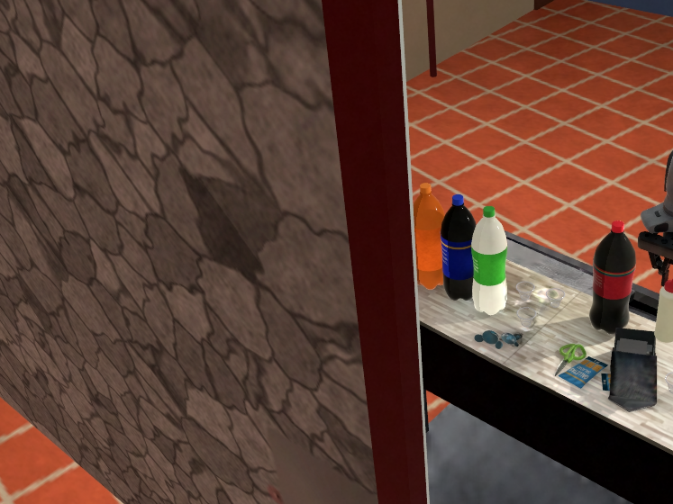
- the black box at [625, 387] depth estimate: 2.11 m
- range to the blue cracker packet at [586, 367]: 2.19 m
- the dark cola bottle at [616, 292] or the point at [530, 480] in front: the dark cola bottle at [616, 292]
- Euclidean the black box at [625, 387]–the dark cola bottle at [616, 292]: 0.25 m
- distance camera to the soda bottle at [486, 233]: 2.26 m
- proximity winner the point at [664, 274] vs the point at [430, 196]: the point at [664, 274]
- depth of the point at [513, 446]: 3.16 m
- depth margin the point at [506, 466] over the point at [464, 300]: 0.62 m
